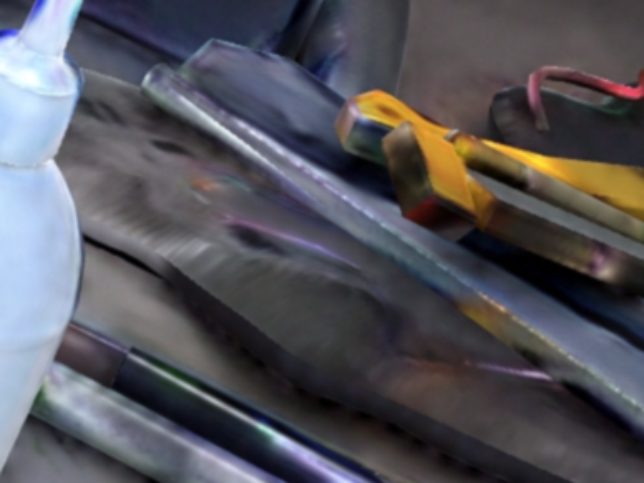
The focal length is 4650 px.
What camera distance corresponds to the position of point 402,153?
75.8cm

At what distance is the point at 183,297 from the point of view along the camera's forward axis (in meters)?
0.78

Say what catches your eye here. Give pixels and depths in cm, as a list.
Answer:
- grey pen (85, 415): 75.1 cm

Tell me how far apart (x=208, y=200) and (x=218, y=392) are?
0.04 m

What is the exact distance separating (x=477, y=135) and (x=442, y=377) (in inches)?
5.65

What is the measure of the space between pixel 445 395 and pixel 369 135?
51mm

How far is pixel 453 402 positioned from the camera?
30.02 inches

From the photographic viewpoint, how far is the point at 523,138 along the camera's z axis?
2.866 ft

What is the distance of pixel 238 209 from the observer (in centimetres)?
78.3

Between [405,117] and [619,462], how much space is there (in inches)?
2.85

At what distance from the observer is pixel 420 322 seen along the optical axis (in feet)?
2.51

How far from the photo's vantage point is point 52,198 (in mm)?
702

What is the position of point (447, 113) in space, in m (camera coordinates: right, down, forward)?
(0.024, -0.025, 0.901)

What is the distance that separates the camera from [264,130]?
799mm

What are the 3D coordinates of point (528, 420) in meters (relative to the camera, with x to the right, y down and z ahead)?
(0.034, 0.029, 0.765)
